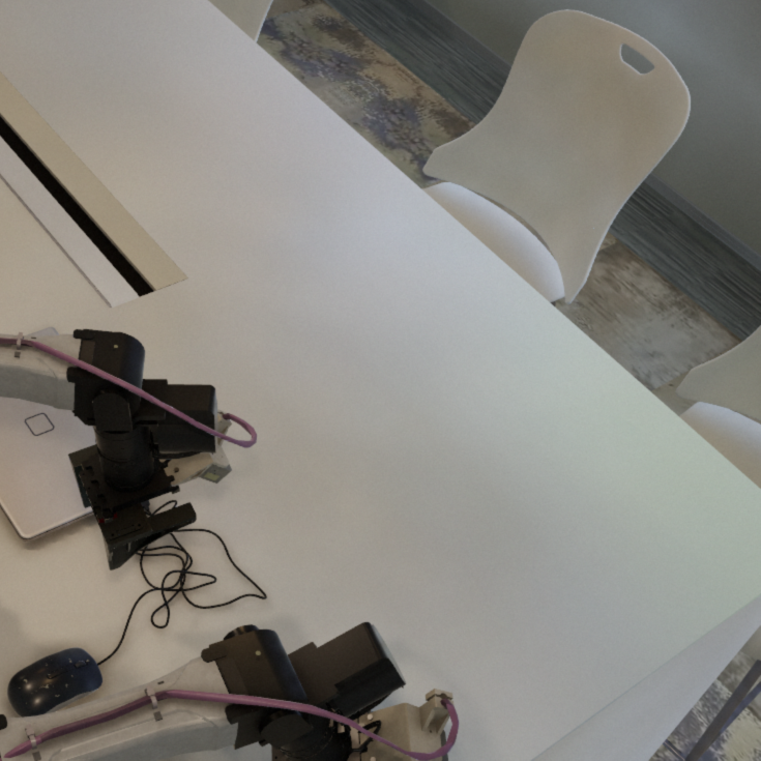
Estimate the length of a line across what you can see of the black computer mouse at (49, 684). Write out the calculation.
Physical size ≈ 11.2 cm
Opposite edges: (10, 704), (95, 661)
Size in the image = sqrt((95 - 10)^2 + (704 - 661)^2) = 95 px
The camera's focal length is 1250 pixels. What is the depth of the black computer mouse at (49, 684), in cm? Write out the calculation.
Distance = focal length * physical size / size in the image = 1250 * 11.2 / 95 = 147.4 cm
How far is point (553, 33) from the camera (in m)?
2.649
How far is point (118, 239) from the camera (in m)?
2.065
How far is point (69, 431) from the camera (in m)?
1.740
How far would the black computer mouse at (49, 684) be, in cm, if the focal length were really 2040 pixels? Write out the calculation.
Distance = focal length * physical size / size in the image = 2040 * 11.2 / 95 = 240.5 cm
